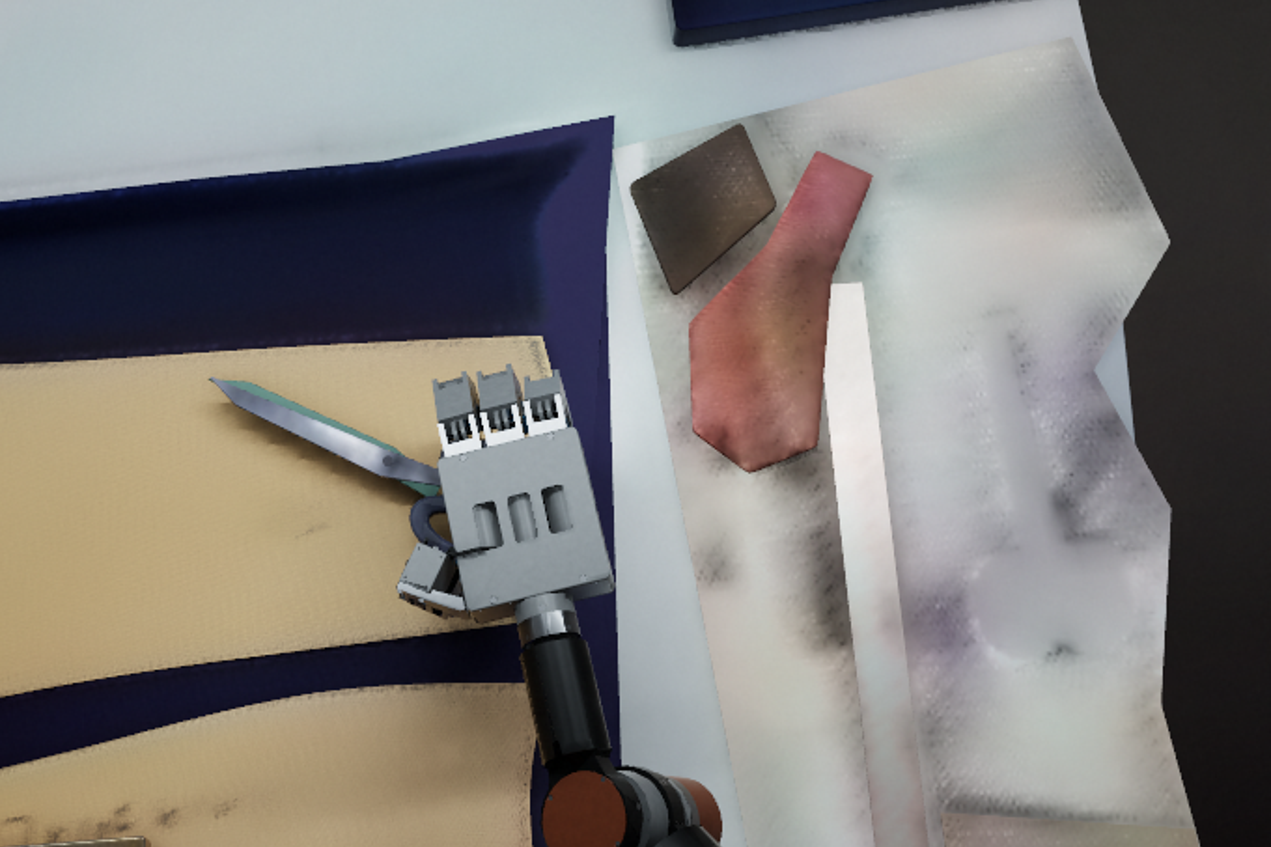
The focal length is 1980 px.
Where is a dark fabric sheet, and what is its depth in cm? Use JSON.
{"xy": [146, 293], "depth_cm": 159.7}
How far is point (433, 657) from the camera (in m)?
1.519
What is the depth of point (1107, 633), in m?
1.541
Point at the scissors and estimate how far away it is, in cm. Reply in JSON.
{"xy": [383, 461], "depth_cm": 152.2}
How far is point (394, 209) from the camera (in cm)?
162.3
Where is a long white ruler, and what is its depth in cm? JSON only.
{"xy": [868, 527], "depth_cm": 155.7}
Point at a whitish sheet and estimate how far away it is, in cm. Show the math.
Pixel: (1031, 236)
Edge pixels: (869, 86), (1011, 816)
Apparent size = sqrt((1011 - 869)^2 + (816 - 86)^2) = 744 px
Real size: about 60.9 cm
Depth = focal length * real size / apparent size = 1980 * 60.9 / 744 = 162.1 cm
